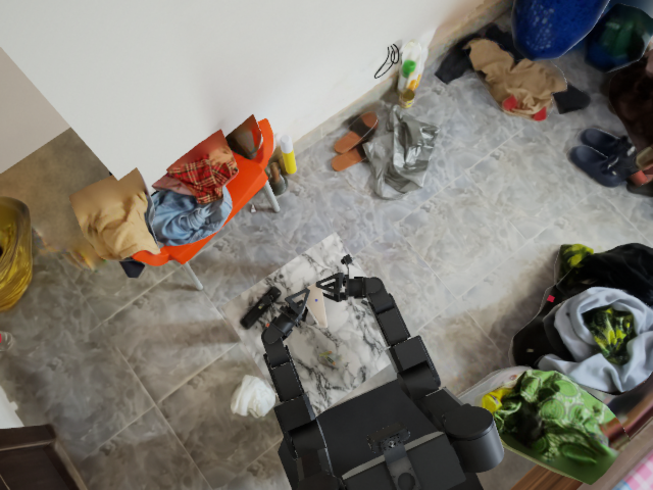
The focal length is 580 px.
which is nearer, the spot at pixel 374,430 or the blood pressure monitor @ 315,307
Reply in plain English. The blood pressure monitor @ 315,307, by the look of it.
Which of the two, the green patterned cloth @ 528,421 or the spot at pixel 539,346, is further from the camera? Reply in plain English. That would be the spot at pixel 539,346.
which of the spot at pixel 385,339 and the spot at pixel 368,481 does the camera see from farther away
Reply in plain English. Farther: the spot at pixel 385,339
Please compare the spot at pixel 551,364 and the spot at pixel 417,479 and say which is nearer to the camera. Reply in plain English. Closer: the spot at pixel 417,479
